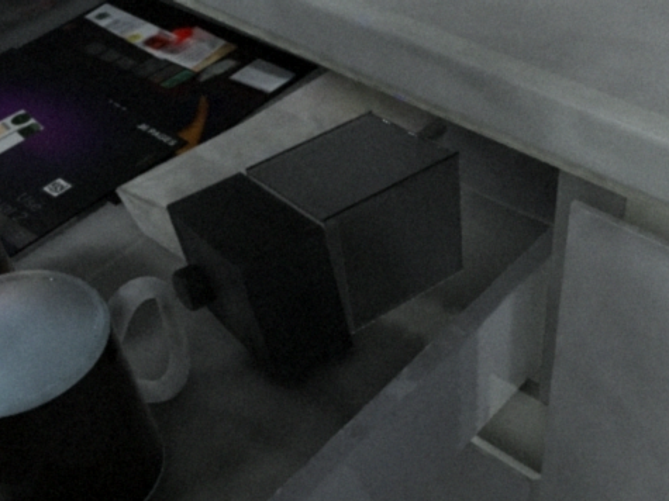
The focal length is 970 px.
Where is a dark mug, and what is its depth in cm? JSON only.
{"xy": [79, 479], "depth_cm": 43.3}
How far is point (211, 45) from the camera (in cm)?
76.1
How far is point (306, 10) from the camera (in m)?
0.43
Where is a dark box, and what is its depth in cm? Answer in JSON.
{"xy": [416, 204], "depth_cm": 52.0}
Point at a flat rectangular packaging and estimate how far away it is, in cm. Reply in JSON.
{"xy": [124, 40], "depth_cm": 77.2}
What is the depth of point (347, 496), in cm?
42.7
